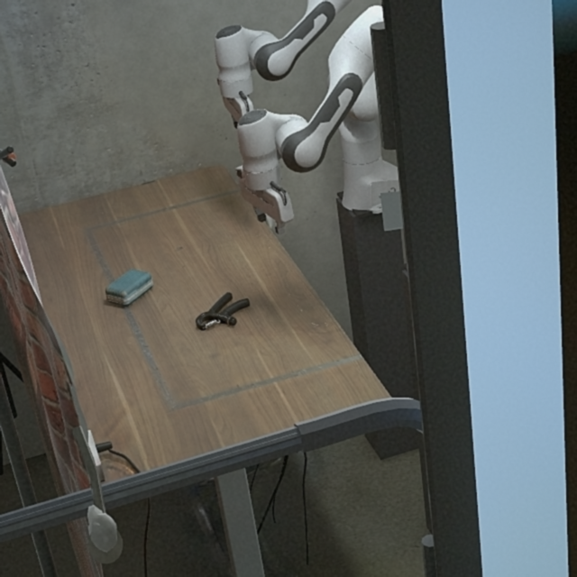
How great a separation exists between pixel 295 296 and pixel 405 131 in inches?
84.76

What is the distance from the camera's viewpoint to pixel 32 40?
3.828 m

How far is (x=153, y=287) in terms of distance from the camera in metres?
3.527

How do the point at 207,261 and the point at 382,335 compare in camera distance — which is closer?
the point at 207,261

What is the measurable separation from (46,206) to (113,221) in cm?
27.4

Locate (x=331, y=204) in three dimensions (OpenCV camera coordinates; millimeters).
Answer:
(142, -279, 4357)

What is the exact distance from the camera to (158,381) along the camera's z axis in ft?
10.236

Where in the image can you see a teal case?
[121, 292]

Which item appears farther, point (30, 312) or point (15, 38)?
point (15, 38)

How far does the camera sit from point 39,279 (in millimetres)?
3652

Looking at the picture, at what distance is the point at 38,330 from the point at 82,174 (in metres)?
1.621

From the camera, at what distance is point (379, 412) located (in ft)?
4.766

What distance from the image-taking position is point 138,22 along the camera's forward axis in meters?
3.902

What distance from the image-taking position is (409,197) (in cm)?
127.9

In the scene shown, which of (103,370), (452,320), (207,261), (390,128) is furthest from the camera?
(207,261)

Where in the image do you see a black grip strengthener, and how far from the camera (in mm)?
(232, 309), 3334 mm

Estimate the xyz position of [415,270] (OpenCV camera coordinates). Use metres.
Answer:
(0.127, -0.019, 1.318)

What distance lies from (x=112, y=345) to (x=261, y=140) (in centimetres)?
65.9

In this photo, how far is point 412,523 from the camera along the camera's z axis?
12.759 feet
